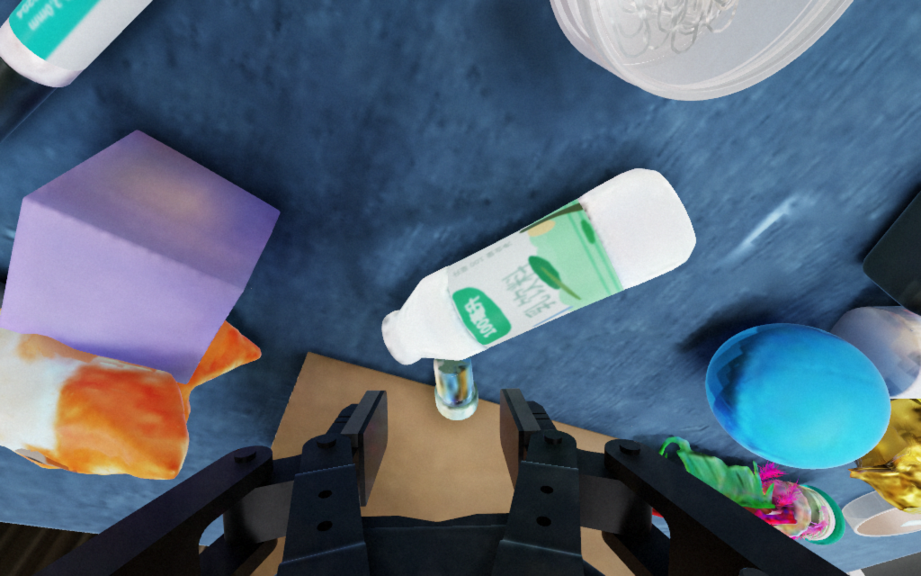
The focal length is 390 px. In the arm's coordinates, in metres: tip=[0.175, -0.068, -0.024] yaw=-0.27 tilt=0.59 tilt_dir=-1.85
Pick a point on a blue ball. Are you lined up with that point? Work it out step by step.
Blue ball: at (809, 379)
Going straight down, the gripper lands at: (444, 355)
Gap right in the image: about 0.145 m
Gap up in the image: about 0.004 m
Image right, in the arm's axes = (cos(yaw), sin(yaw)) = (cos(-0.27), sin(-0.27)) = (0.964, -0.267)
Image up, in the arm's axes = (-sin(yaw), cos(yaw)) = (0.267, 0.964)
Move = gap right * image right + gap up * image up = 0.145 * (0.964, -0.267) + 0.004 * (0.267, 0.964) = (0.141, -0.035) m
New position = tip + move = (0.175, -0.068) + (0.141, -0.035) = (0.316, -0.103) m
Distance to move = sqrt(0.141^2 + (-0.035)^2) = 0.145 m
Lined up (within 0.02 m)? 0.145 >= 0.02, so no
